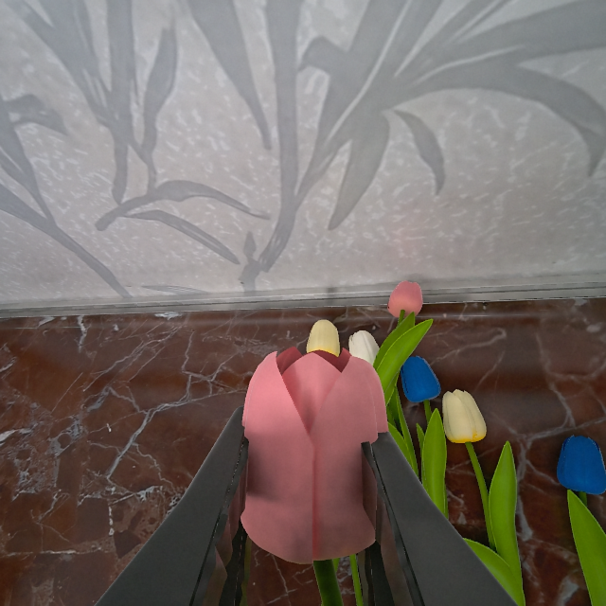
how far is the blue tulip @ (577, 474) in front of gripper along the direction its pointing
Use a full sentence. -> The remaining forward travel before the fingers are even with the blue tulip @ (577, 474) is 9.9 centimeters.
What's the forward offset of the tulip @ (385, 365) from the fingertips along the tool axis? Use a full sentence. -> Depth-wise, along the approach, the tulip @ (385, 365) lies in front of the fingers by 18.1 centimeters.
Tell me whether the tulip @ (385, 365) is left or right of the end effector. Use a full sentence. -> With the gripper as reference, the tulip @ (385, 365) sits to the right.
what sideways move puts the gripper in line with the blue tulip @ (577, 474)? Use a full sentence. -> Lining my fingers up with the blue tulip @ (577, 474) takes a sideways move of 21.7 centimeters right.
